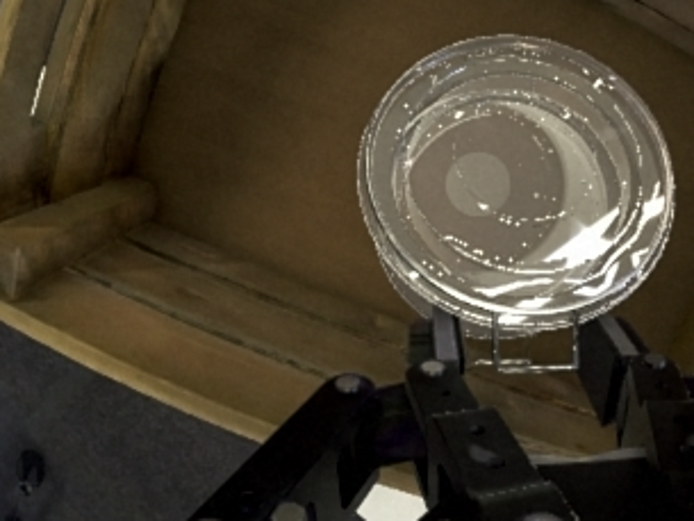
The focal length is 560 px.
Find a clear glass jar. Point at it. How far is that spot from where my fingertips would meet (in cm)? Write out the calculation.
Where the fingertips would meet: pixel (513, 328), depth ~ 16.8 cm
Clear glass jar: pixel (535, 221), depth ~ 14.6 cm
Ahead = object depth - fingertip depth = 14.6 - 16.8 = -2.2 cm
Right of the fingertips ~ 0.2 cm
Down from the fingertips ~ -3.1 cm
Total distance = sqrt(ahead**2 + right**2 + down**2) = sqrt((-2.2)**2 + 0.2**2 + (-3.1)**2) = 3.8 cm
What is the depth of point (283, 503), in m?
0.083
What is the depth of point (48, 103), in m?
0.188
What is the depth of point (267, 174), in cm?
28.8
